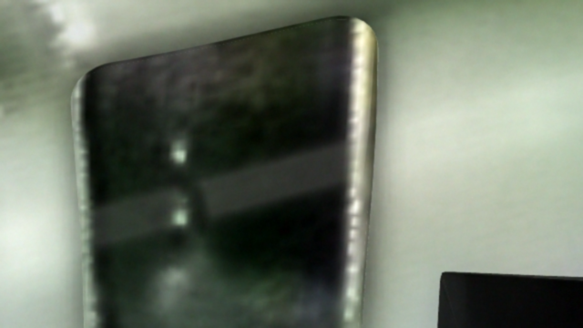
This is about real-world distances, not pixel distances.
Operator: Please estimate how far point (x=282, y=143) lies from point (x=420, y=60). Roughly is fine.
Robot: 2 in
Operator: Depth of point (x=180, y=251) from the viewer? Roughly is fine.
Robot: 6 in
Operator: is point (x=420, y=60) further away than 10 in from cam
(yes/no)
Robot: No
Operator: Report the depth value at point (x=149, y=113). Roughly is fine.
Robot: 6 in
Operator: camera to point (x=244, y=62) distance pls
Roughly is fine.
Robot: 6 in
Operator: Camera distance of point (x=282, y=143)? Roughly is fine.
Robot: 6 in
